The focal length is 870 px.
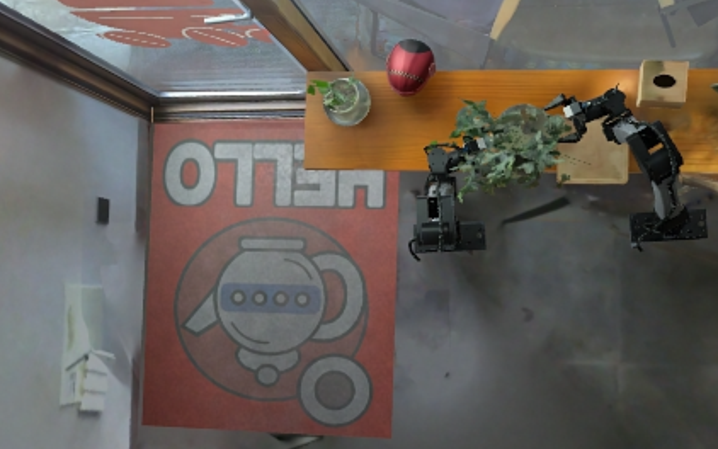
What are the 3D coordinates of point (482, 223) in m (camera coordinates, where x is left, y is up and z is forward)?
(-0.360, 0.002, 2.526)

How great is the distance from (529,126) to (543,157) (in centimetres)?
11.4

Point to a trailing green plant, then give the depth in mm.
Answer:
[536, 136], 2307 mm

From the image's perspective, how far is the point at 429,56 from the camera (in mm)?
2514

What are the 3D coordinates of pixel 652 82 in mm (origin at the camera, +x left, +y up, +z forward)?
(-811, 392, 2385)

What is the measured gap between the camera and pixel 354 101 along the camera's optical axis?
2555 millimetres

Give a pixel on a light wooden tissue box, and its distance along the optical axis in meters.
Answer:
[662, 84], 2.461 meters

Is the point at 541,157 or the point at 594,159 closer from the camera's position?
the point at 541,157

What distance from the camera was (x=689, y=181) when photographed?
2.43 metres

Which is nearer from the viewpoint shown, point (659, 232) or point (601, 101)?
point (601, 101)

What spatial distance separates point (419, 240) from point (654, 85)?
32.32 inches

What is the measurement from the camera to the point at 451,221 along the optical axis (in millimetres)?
2140

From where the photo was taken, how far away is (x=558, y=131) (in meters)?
2.33

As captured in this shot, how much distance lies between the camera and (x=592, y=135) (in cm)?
248.4

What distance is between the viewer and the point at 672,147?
2.08 m

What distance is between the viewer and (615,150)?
8.098ft

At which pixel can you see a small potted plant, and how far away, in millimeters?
[341, 89], 2568 millimeters

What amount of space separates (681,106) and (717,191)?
26.4 cm

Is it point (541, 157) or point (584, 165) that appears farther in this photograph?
point (584, 165)

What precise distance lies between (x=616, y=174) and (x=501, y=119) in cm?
38.7
